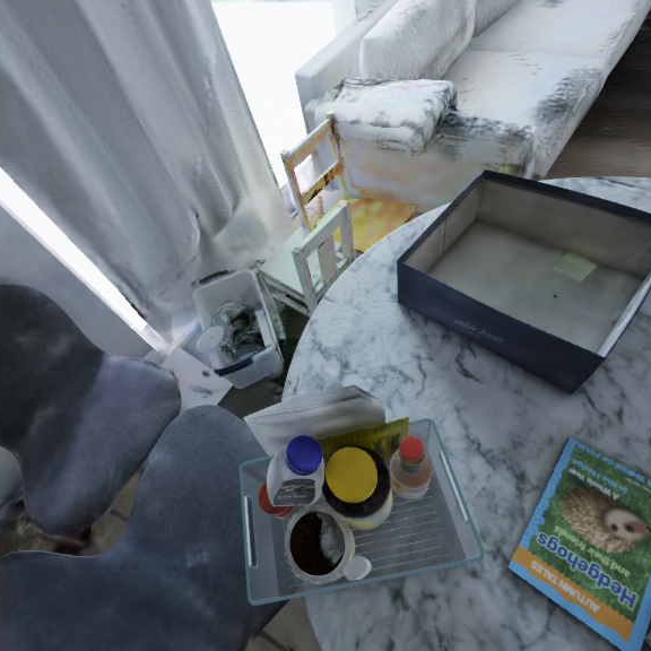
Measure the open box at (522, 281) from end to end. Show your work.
Physical span ≈ 30.7 cm
Opposite edges: (486, 350), (571, 190)
Apparent span = sqrt((571 - 486)^2 + (350 - 190)^2) = 181 px
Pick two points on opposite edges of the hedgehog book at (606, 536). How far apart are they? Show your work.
Physical span ≈ 19.4 cm
Opposite edges: (570, 614), (638, 472)
Apparent span = sqrt((638 - 570)^2 + (614 - 472)^2) = 157 px
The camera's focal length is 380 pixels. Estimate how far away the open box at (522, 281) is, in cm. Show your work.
Depth = focal length * physical span / apparent span = 380 * 30.7 / 181 = 64.5 cm
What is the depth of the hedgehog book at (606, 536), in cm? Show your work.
Depth = focal length * physical span / apparent span = 380 * 19.4 / 157 = 47.0 cm
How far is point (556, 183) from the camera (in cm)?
78.7
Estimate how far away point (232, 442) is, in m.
0.95
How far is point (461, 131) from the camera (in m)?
1.28
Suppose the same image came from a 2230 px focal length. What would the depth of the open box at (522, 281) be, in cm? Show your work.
Depth = focal length * physical span / apparent span = 2230 * 30.7 / 181 = 378.2 cm
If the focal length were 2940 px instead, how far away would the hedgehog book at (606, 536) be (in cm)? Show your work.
Depth = focal length * physical span / apparent span = 2940 * 19.4 / 157 = 363.3 cm
